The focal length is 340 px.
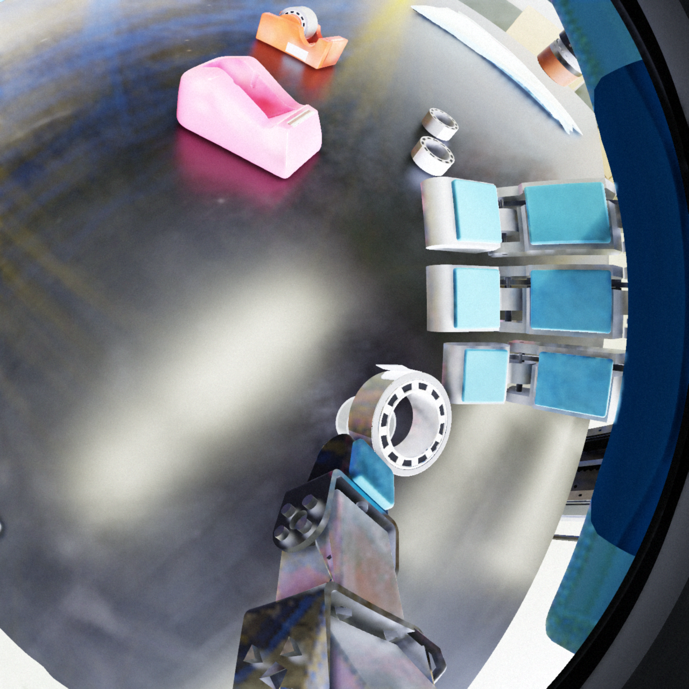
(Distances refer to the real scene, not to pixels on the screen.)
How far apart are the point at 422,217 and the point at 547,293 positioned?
0.149 metres

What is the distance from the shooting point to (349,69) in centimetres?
28.4

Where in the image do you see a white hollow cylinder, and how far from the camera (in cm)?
(447, 127), 27.5 cm

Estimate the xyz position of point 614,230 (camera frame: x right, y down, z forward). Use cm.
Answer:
(9.6, -4.1, 8.8)

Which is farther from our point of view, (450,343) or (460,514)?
(460,514)

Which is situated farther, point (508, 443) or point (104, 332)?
point (508, 443)

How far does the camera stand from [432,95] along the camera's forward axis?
12.96 inches

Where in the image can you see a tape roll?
[363,419]

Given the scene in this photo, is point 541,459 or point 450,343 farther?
point 541,459

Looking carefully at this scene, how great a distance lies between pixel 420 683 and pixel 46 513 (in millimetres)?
158

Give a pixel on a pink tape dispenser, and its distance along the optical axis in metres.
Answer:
(274,127), 0.168 metres

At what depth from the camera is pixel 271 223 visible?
18.4 centimetres

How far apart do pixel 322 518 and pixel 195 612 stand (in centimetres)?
10.4

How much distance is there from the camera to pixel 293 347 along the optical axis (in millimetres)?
166

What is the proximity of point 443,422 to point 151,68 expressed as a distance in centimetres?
35.1

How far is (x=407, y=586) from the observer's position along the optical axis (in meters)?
0.146

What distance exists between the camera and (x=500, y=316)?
23.2 centimetres

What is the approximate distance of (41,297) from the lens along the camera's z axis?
12.2 cm

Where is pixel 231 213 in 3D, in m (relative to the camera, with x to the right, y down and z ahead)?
(-0.065, -0.075, 0.176)

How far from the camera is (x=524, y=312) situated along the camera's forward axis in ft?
0.388
